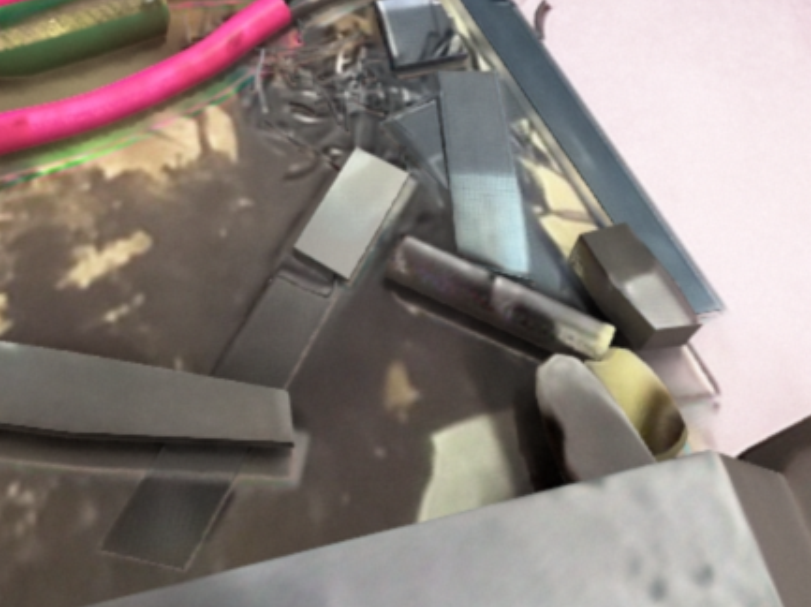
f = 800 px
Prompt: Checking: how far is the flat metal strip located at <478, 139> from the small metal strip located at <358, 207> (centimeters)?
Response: 5.2 centimetres.

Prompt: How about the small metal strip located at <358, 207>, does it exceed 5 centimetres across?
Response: No.

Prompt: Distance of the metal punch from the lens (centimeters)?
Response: 24.5 centimetres.

